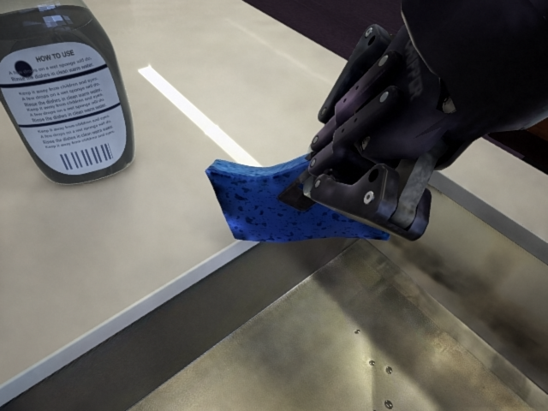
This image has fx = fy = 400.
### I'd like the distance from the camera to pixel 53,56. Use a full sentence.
Pixel 53,56 lies at roughly 27 centimetres from the camera.

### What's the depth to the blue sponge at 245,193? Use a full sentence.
The scene depth at the blue sponge at 245,193 is 25 centimetres.

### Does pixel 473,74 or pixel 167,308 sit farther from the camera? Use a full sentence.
Of pixel 473,74 and pixel 167,308, the camera is farther from pixel 167,308.

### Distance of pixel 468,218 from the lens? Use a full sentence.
The depth of pixel 468,218 is 39 centimetres.

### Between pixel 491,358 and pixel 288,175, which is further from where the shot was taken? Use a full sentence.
Of the two, pixel 288,175 and pixel 491,358, the farther is pixel 491,358.

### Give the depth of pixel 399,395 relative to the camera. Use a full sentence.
The camera sees pixel 399,395 at a depth of 41 centimetres.

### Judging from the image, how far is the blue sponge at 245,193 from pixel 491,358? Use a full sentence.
A string stretched from the blue sponge at 245,193 to pixel 491,358 would measure 36 centimetres.

